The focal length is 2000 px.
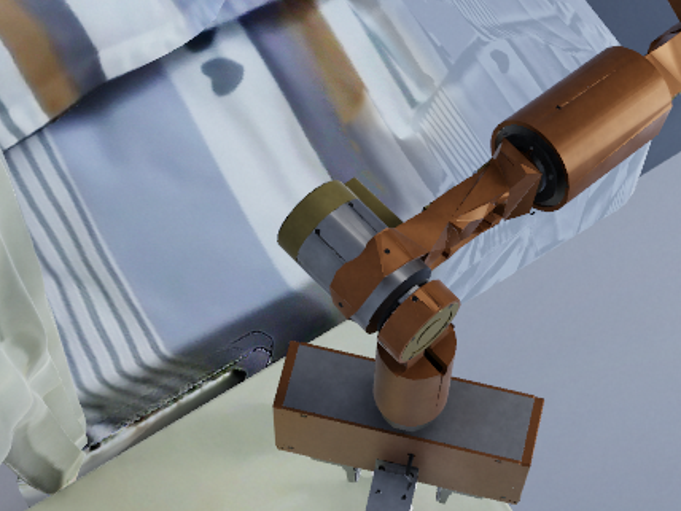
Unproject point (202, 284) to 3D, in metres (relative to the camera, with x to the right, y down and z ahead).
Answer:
(-0.113, 0.023, 1.642)

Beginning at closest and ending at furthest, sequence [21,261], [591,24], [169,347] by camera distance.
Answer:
[21,261] → [169,347] → [591,24]

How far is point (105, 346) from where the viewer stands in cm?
162.1

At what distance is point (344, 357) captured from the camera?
1190 mm

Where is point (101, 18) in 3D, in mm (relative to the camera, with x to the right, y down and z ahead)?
(-199, -197, 1669)

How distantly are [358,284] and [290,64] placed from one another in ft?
2.299

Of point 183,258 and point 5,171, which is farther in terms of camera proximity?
point 183,258

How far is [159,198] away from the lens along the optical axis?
1.671 metres

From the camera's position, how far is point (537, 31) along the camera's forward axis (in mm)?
1733

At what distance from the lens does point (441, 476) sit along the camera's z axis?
122.3cm

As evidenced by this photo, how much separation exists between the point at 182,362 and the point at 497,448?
1.642 feet

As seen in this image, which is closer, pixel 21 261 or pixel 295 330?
pixel 21 261

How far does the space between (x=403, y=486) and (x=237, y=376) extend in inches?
16.82

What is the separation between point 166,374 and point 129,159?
193mm

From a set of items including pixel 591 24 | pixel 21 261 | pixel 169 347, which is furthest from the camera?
pixel 591 24

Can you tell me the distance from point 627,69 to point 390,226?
6.97 inches

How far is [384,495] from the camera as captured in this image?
1234 millimetres

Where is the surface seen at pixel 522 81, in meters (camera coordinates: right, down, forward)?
(0.156, -0.149, 1.714)

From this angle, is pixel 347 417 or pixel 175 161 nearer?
pixel 347 417

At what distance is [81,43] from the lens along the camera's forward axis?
1.669 m

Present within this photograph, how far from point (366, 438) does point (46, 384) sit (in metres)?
0.249

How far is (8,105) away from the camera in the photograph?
165.7 cm

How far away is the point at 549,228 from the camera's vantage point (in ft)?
5.878
